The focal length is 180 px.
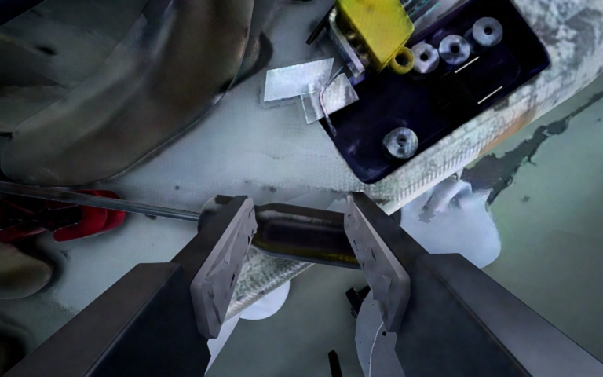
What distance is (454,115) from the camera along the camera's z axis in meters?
0.135

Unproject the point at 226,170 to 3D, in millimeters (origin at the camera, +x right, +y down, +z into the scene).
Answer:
(-49, -12, 119)

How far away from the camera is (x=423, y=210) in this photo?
0.863 m

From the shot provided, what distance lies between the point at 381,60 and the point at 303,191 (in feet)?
0.295

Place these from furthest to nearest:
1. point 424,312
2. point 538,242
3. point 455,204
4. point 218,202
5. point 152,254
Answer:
point 538,242
point 455,204
point 152,254
point 218,202
point 424,312

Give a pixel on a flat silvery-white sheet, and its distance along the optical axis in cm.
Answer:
[314,75], 12.1 cm

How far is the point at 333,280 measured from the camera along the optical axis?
894 mm

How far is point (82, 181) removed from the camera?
11.2 cm

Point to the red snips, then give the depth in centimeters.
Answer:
[66,214], 10.8 centimeters

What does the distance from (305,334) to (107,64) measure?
110.1 cm

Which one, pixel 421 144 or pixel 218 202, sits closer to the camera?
pixel 218 202

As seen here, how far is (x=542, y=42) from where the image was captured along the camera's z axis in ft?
0.412

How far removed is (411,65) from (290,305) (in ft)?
3.317

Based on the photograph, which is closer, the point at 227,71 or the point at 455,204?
the point at 227,71

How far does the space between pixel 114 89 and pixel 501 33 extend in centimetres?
26.1

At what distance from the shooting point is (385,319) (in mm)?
38

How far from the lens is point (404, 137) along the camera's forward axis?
12.6 centimetres

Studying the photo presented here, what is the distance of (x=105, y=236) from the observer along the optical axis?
116 millimetres

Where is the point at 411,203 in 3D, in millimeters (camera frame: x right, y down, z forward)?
(519, 69, 872)
